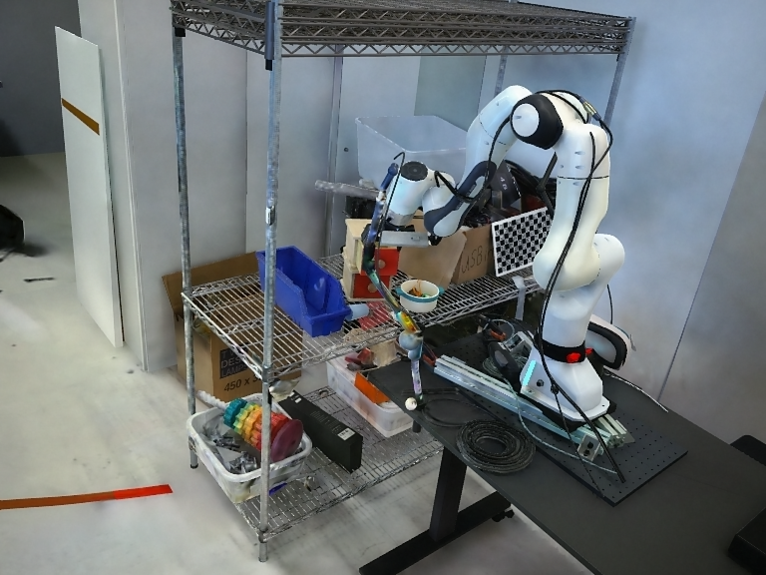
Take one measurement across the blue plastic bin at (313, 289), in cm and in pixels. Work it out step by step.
Actual size: about 17.6 cm
Opposite edges: (287, 314), (325, 270)
Apparent size = sqrt((325 - 287)^2 + (314 - 270)^2) = 58 px
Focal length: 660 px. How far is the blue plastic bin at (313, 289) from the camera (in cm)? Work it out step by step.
Depth = focal length * actual size / apparent size = 660 * 17.6 / 58 = 200.3 cm
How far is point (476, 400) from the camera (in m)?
1.65
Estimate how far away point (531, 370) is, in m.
1.59
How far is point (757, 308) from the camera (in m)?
2.12
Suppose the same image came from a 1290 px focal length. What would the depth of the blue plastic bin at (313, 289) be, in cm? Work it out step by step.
Depth = focal length * actual size / apparent size = 1290 * 17.6 / 58 = 391.4 cm
